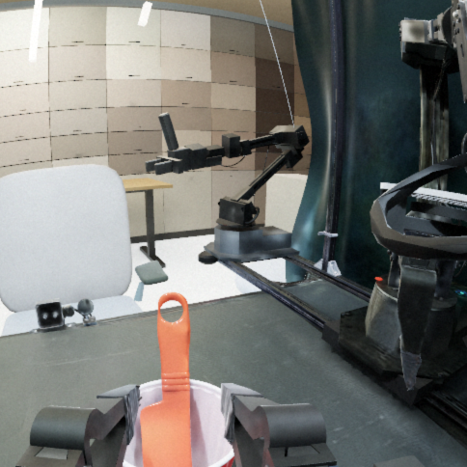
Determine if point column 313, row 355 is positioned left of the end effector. no
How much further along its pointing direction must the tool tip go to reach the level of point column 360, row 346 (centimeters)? 24.9 centimeters
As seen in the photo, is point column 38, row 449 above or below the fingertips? below
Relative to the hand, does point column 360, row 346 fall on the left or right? right
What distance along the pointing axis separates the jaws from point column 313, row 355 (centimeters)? 31.1 centimeters
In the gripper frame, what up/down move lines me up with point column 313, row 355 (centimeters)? down by 8.0 centimeters
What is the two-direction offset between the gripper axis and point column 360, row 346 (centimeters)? right by 23.3 centimeters and down by 5.2 centimeters
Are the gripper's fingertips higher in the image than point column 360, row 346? no
